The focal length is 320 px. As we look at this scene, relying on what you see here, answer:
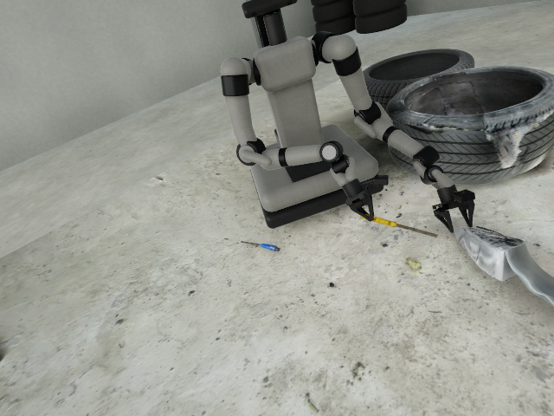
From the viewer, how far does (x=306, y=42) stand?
105.5 centimetres

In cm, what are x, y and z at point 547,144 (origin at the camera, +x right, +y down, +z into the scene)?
(94.9, -22.3, 112.2)

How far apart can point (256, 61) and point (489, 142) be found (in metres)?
0.836

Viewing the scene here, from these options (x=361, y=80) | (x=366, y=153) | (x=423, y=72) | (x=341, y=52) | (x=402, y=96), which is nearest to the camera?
(x=341, y=52)

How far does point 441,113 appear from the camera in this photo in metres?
1.651

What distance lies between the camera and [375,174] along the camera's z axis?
1.225 m

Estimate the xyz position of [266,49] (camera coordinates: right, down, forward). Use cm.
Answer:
(-3.6, -52.3, 106.0)

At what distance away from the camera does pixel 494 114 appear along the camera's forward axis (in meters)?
1.080

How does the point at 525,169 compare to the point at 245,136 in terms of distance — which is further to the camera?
the point at 525,169

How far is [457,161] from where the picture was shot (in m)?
1.169

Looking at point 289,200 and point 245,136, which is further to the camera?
point 289,200

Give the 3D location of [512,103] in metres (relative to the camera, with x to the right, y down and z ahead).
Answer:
(1.068, -0.472, 1.449)

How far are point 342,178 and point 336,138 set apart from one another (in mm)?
461

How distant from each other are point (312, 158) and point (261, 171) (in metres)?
0.374

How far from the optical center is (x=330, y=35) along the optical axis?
108.0 centimetres

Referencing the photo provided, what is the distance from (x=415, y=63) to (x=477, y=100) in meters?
0.681

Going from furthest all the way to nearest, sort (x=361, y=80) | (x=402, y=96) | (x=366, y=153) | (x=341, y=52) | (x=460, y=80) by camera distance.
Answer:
(x=460, y=80), (x=402, y=96), (x=366, y=153), (x=361, y=80), (x=341, y=52)

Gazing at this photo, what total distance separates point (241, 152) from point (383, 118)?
548mm

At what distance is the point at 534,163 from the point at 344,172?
72.8cm

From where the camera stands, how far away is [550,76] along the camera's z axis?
1188mm

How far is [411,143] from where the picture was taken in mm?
1086

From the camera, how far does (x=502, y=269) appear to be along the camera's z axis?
0.793 m

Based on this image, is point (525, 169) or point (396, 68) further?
point (396, 68)
